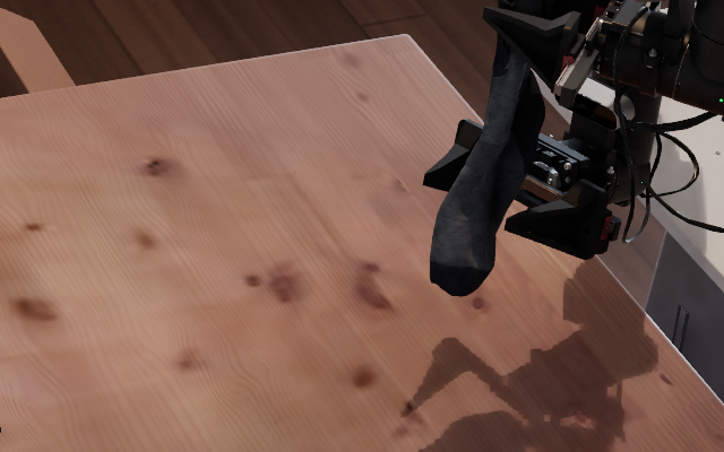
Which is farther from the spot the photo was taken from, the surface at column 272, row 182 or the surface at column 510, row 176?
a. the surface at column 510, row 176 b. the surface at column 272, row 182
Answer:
b
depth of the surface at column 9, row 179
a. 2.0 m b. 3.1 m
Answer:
a
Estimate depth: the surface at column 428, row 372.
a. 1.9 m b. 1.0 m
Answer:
a
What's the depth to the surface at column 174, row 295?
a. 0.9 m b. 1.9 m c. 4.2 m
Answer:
b
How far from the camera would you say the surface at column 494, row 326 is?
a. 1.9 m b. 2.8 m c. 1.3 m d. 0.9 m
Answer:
a
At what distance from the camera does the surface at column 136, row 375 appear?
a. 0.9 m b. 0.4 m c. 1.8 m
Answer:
c
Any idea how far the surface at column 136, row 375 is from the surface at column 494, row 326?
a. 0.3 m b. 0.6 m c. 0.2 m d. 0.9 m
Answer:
a
